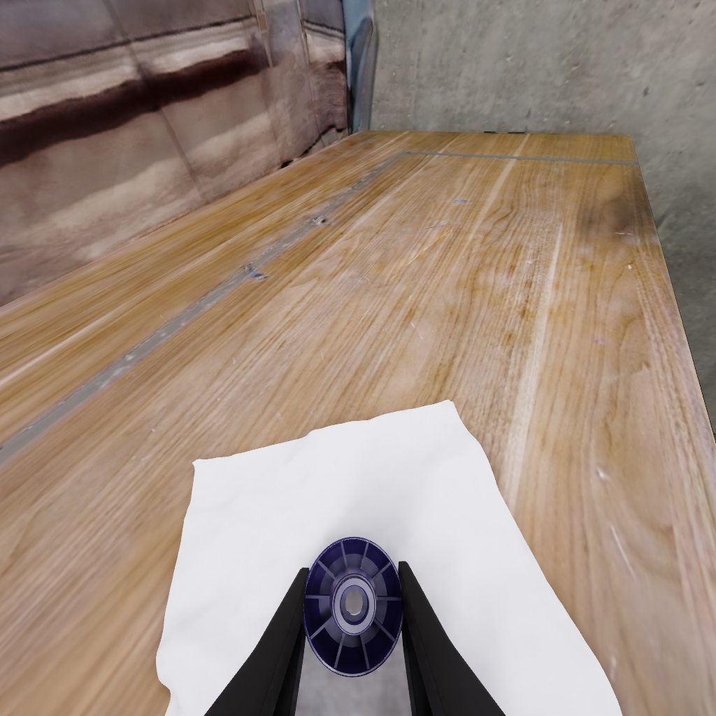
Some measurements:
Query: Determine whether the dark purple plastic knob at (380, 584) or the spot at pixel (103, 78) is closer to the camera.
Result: The dark purple plastic knob at (380, 584) is the nearer one.
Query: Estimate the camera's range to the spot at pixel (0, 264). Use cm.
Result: That's 33.5 cm.
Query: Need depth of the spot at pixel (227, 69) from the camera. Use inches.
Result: 19.1 in or so.
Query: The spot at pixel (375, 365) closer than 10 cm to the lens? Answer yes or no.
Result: no
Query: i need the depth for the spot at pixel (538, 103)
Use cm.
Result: I'd estimate 65.4 cm.
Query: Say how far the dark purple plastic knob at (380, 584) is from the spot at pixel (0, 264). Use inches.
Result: The distance is about 22.3 in.
